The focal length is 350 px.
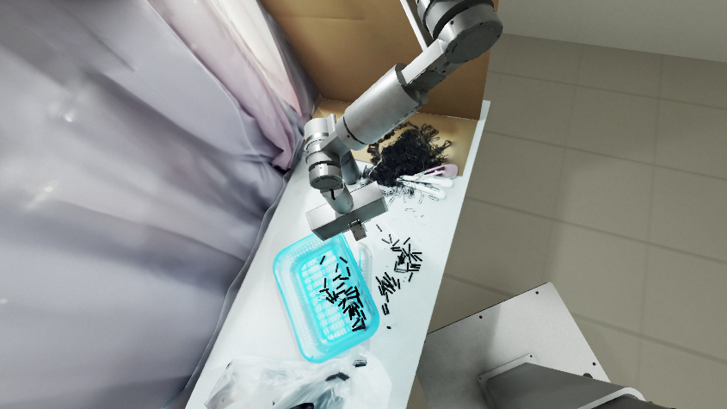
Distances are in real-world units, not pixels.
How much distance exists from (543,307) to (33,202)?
1240 millimetres

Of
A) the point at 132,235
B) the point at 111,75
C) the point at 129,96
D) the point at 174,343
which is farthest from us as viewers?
the point at 174,343

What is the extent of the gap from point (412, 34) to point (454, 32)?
43.4 centimetres

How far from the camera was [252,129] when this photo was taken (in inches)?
33.99

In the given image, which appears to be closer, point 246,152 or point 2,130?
point 2,130

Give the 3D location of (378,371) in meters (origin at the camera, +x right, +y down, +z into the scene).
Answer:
(0.040, 0.389, 0.836)

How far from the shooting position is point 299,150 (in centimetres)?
111.4

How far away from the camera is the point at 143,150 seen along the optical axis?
665mm

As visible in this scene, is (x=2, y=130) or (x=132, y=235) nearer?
(x=2, y=130)

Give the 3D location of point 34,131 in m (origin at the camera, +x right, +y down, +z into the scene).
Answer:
(-0.439, -0.100, 0.497)

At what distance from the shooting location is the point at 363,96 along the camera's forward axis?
511 millimetres

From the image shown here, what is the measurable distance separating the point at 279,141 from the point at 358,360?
0.58 metres

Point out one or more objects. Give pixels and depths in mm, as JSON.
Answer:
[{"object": "blue plastic basket", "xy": [323, 337], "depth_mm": 888}]

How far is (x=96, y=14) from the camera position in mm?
473

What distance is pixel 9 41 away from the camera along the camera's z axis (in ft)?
1.50

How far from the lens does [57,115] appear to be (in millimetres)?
527

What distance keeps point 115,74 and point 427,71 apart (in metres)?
0.47

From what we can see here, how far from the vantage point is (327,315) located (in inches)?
35.65
